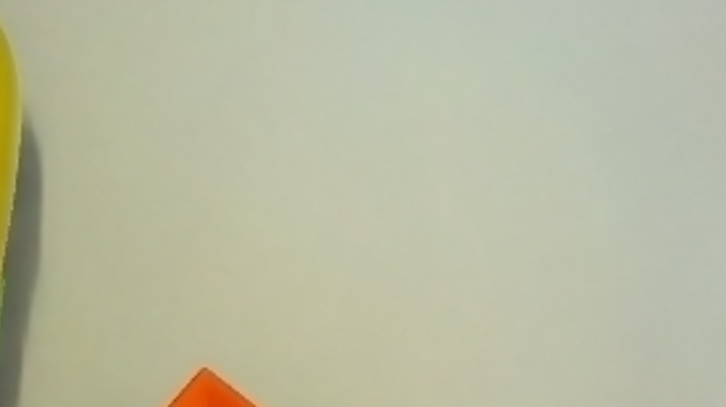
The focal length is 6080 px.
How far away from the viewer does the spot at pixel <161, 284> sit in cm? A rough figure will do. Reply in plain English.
144 cm.
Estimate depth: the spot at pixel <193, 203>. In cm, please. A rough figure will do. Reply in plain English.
That's 144 cm.
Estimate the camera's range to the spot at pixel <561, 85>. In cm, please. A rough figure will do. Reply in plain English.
It's roughly 146 cm from the lens.
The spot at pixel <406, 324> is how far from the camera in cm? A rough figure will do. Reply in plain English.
The camera is 144 cm from the spot at pixel <406, 324>.
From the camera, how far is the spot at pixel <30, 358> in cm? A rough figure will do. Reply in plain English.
Depth: 143 cm.
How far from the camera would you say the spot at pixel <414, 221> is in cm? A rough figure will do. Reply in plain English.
The depth is 145 cm.
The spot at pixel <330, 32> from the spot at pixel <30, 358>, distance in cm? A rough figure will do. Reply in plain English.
They're about 11 cm apart.
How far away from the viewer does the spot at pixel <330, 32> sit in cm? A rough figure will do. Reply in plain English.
Its depth is about 146 cm.
